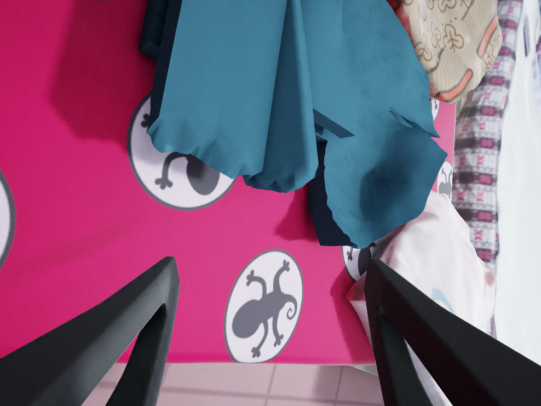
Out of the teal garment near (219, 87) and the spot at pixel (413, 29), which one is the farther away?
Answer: spot at pixel (413, 29)
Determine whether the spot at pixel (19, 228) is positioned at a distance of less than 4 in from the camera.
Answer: No
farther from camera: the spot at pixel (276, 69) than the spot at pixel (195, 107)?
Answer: Yes
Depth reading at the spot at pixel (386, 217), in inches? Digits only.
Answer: 17.8
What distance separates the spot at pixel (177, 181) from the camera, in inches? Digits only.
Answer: 12.2
